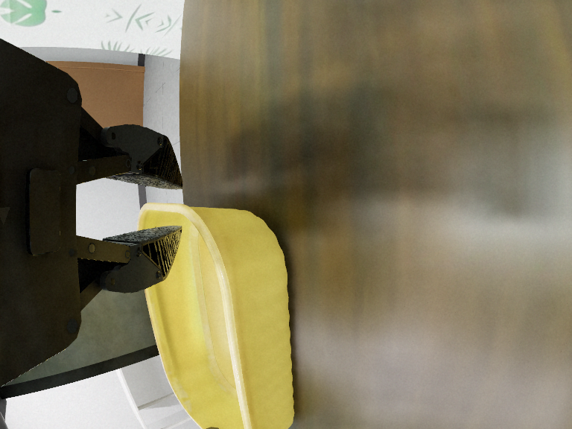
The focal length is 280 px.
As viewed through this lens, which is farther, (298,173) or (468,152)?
(298,173)

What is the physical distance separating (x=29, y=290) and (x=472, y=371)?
0.619 ft

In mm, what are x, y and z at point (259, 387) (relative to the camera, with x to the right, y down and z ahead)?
(-19, 122, 168)

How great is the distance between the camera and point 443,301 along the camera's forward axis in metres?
0.122

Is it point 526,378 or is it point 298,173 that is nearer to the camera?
point 526,378

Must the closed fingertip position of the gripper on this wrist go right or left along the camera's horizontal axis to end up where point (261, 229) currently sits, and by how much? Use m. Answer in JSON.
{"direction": "right", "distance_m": 0.064}

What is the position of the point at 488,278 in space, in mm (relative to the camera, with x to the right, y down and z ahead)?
(97, 30, 105)

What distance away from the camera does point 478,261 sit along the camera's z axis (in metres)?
0.108

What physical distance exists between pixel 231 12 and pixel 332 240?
0.227m

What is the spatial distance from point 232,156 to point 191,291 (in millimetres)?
162

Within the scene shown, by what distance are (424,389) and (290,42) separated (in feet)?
0.803

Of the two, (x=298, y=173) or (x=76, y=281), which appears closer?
(x=76, y=281)

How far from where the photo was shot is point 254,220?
192 mm

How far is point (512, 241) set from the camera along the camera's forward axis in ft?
0.315

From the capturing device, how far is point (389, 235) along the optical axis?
0.465 ft

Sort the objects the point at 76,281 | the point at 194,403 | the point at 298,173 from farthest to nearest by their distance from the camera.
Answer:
the point at 194,403 > the point at 298,173 > the point at 76,281

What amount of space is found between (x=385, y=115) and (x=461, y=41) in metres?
0.058

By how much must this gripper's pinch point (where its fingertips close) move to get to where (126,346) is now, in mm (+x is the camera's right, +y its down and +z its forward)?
(-119, 170, 87)

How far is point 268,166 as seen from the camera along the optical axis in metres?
0.200

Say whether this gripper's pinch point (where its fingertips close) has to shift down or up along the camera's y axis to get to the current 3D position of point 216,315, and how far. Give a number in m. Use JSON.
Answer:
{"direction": "down", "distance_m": 0.115}

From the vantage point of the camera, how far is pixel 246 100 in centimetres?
20.9

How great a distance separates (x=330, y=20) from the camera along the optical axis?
145 millimetres

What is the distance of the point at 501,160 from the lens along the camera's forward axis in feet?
0.315

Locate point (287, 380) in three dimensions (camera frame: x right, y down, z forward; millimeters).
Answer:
(1, 133, 195)

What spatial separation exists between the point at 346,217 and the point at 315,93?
0.080 m

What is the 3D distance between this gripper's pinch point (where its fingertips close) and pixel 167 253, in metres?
0.049

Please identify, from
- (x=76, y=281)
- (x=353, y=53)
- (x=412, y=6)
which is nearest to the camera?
(x=76, y=281)
